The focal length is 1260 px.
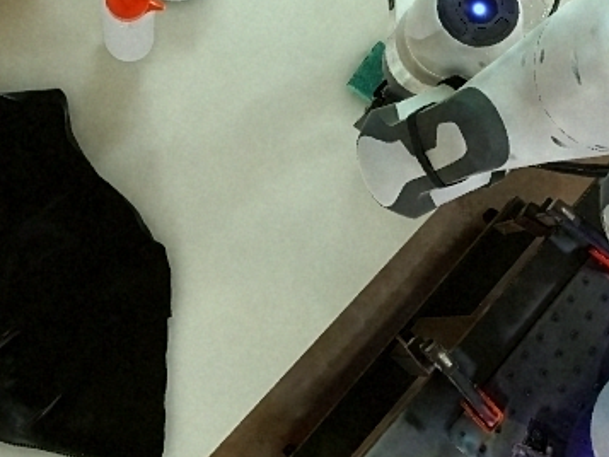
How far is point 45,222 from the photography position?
4.142 ft

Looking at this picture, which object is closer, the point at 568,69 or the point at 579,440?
the point at 568,69

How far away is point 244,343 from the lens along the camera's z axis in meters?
1.349

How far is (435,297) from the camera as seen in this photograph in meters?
2.042

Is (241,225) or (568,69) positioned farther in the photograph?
(241,225)

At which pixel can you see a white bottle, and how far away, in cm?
(139,34), 123.7 cm

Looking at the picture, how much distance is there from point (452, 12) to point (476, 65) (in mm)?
49

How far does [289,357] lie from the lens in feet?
4.440

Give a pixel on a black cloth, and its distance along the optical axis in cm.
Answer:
[9,212], 125.4 cm

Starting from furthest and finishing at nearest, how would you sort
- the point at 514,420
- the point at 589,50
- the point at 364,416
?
1. the point at 364,416
2. the point at 514,420
3. the point at 589,50

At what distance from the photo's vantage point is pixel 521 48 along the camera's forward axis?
2.838 feet

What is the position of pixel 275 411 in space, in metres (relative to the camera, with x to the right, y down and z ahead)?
(-0.048, 0.302, 2.117)

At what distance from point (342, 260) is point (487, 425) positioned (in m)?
0.233

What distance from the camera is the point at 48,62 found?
134.4 centimetres

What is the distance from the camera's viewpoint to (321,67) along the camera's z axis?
4.531ft

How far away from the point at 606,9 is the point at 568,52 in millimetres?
40

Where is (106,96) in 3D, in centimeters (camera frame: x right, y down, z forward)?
(-21.2, -14.2, 135.0)

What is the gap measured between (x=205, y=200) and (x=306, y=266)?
0.129 metres

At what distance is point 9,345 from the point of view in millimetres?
1249
